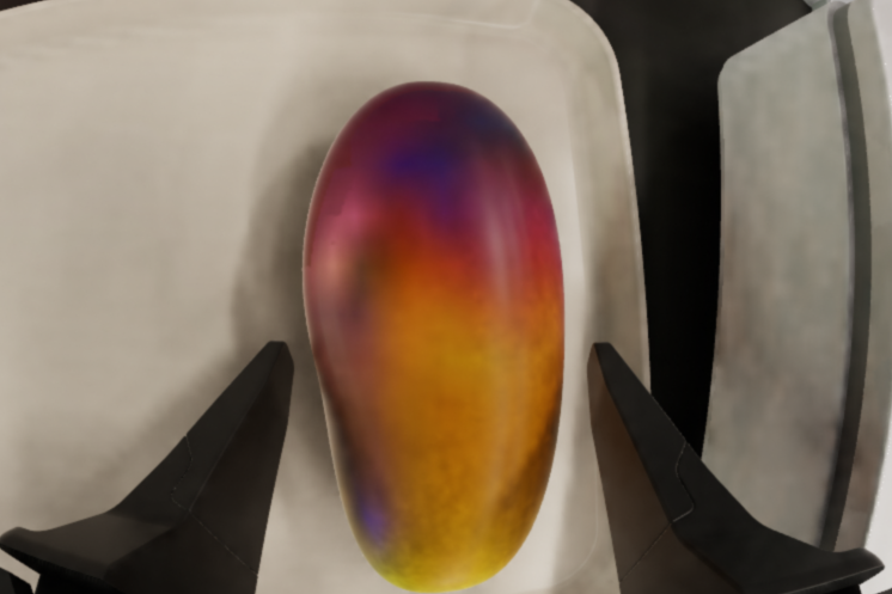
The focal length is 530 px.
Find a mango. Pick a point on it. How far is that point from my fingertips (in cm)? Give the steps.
Where the fingertips would meet: pixel (437, 356), depth ≈ 12.6 cm
Mango: pixel (447, 238), depth ≈ 10.6 cm
Ahead = object depth − fingertip depth = 10.6 − 12.6 = -2.0 cm
Right of the fingertips ≈ 0.3 cm
Down from the fingertips ≈ -2.6 cm
Distance = √(ahead² + right² + down²) = √((-2.0)² + 0.3² + (-2.6)²) = 3.3 cm
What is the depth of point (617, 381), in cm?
10.9
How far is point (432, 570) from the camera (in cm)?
11.2
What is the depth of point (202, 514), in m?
0.082
